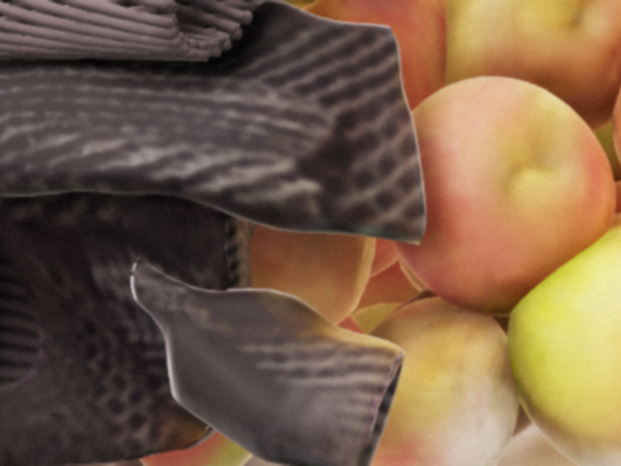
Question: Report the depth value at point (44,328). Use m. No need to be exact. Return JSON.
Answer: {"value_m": 0.31}

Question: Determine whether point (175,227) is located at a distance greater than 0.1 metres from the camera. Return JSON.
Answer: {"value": true}

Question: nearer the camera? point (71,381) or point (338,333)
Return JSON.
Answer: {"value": "point (338,333)"}

